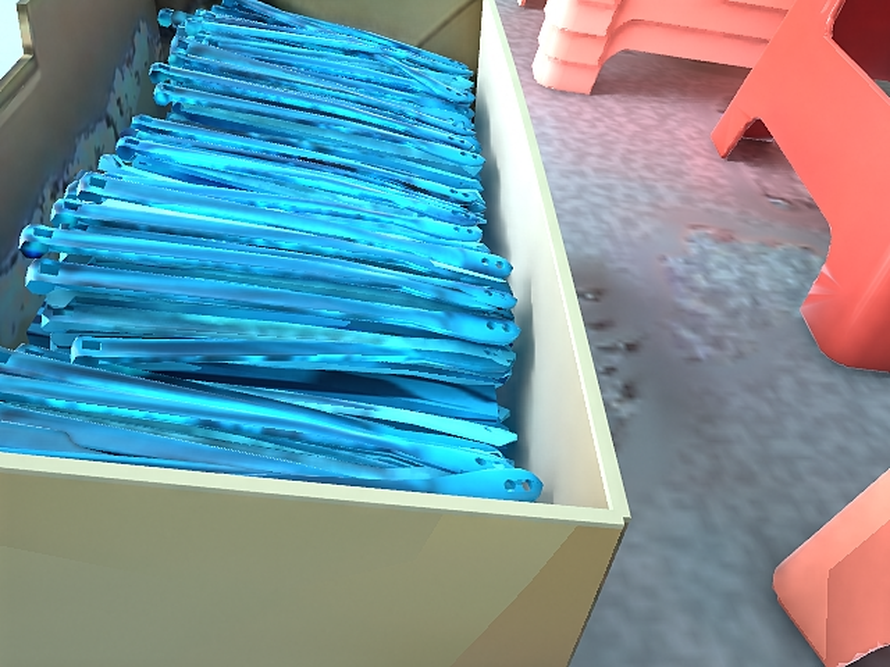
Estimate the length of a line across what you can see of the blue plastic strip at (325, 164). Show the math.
Real span ≈ 14.1 cm
Endpoints: (132, 119), (476, 199)
Span in the image = √((476 − 132)² + (199 − 119)²) = 353 px
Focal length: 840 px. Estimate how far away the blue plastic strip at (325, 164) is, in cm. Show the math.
Distance = focal length × real span ÷ span in the image = 840 × 14.1 ÷ 353 = 33.6 cm
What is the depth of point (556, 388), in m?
0.221
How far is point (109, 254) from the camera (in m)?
0.226
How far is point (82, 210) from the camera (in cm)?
23.6
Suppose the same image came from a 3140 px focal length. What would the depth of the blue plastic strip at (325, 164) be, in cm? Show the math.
Distance = focal length × real span ÷ span in the image = 3140 × 14.1 ÷ 353 = 125.4 cm
